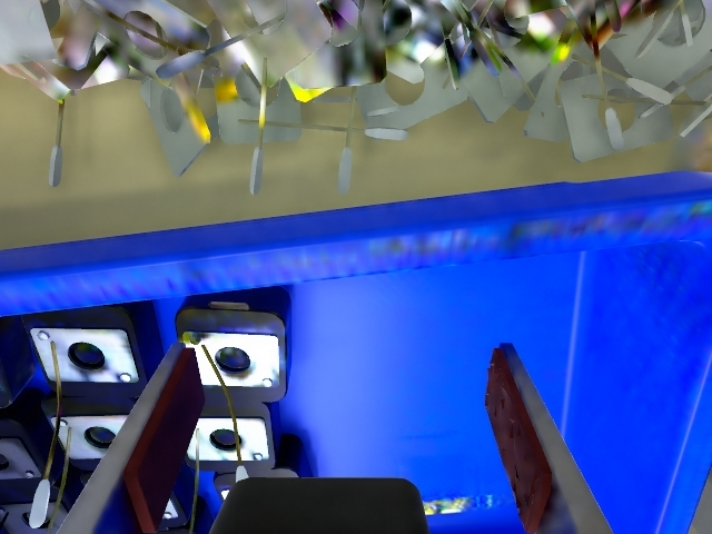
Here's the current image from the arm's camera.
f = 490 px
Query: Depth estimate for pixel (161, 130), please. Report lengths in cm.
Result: Around 18 centimetres
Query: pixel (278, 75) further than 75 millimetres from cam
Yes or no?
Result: Yes
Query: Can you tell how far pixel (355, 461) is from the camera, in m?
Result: Around 0.28 metres
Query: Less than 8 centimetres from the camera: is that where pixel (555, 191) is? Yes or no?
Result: No
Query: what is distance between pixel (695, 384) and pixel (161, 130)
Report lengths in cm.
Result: Around 21 centimetres
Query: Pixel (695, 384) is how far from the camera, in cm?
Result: Around 17 centimetres
